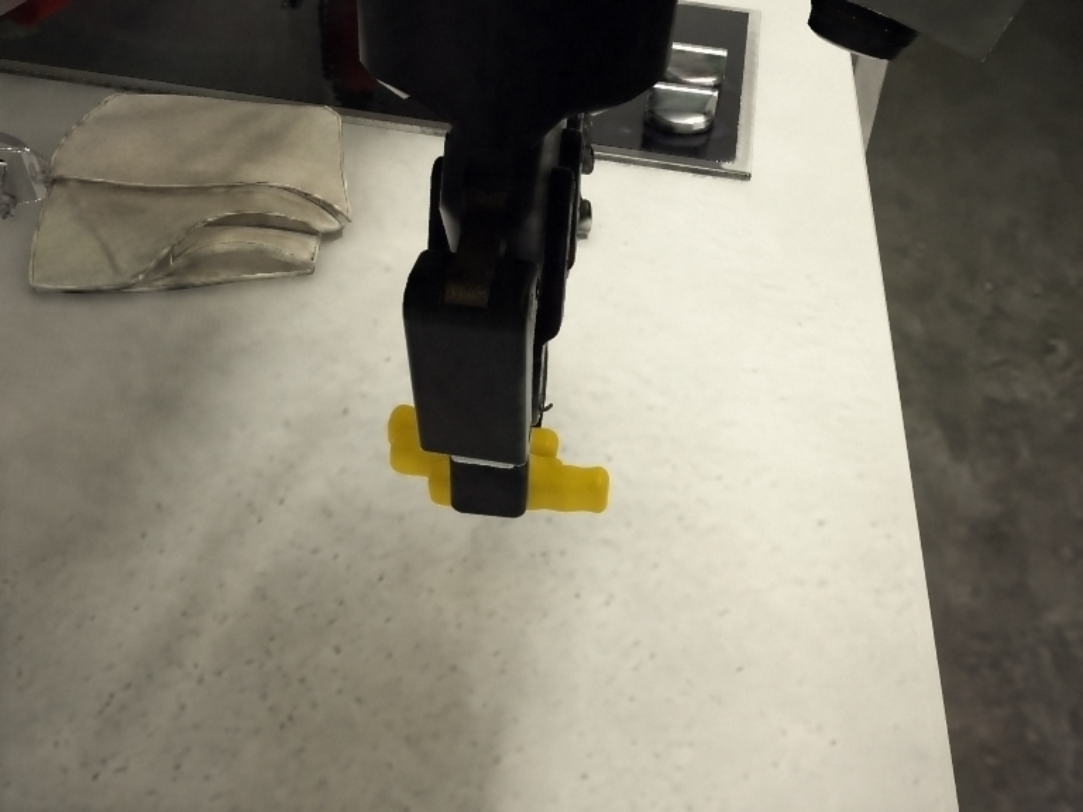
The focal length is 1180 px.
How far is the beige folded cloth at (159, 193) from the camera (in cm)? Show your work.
Actual size ≈ 14.5 cm
Endpoints: (46, 193), (348, 193)
Apparent size = 348 - 46 = 302 px
Distance = focal length × actual size / apparent size = 1180 × 14.5 / 302 = 56.7 cm
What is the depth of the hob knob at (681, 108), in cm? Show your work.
Actual size ≈ 4.2 cm
Endpoints: (646, 104), (714, 112)
Apparent size = √((714 - 646)² + (112 - 104)²) = 68 px
Distance = focal length × actual size / apparent size = 1180 × 4.2 / 68 = 72.9 cm
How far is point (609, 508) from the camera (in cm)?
43.7
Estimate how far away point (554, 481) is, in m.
0.34
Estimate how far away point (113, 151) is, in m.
0.60
